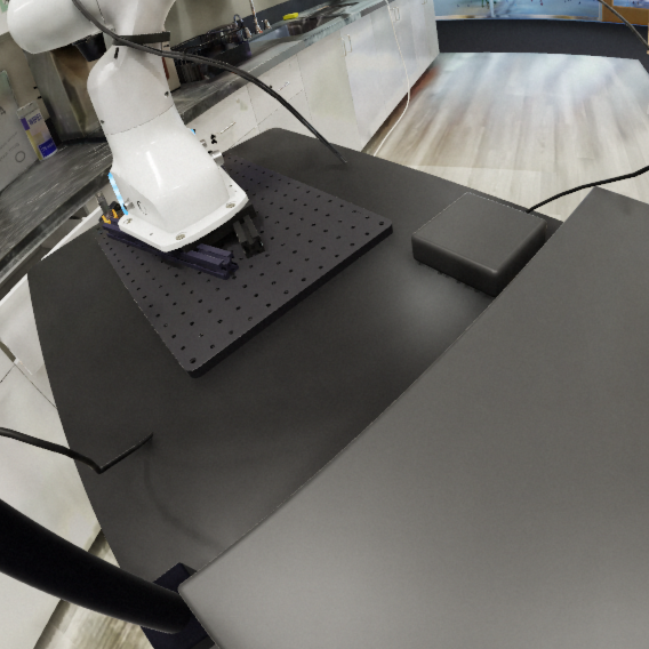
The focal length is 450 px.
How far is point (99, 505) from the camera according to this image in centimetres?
37.0

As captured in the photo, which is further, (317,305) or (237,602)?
(317,305)

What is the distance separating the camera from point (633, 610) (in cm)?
15.2

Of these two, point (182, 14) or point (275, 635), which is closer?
point (275, 635)

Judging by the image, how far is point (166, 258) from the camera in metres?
0.60

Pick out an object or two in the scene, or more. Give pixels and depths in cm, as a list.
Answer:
- small dark grey box (462,253): 43.7 cm
- large dark grey box (493,558): 19.6 cm

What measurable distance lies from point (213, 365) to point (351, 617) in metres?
0.31

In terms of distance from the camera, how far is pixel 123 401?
0.45 m

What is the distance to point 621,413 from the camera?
22.4 cm

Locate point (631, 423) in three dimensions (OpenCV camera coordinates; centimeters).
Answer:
(17.6, 6.6, 21.8)

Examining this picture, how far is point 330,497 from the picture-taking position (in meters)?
0.24

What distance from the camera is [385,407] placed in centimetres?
38.4

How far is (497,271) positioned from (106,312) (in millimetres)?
494

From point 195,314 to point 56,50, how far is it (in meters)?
1.20

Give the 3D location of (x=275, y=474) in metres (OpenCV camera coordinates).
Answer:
(-0.042, 0.126, 0.363)

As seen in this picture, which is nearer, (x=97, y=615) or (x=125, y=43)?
(x=125, y=43)

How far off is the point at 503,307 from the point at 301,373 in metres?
0.20

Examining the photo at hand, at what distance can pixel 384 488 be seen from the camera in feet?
0.79
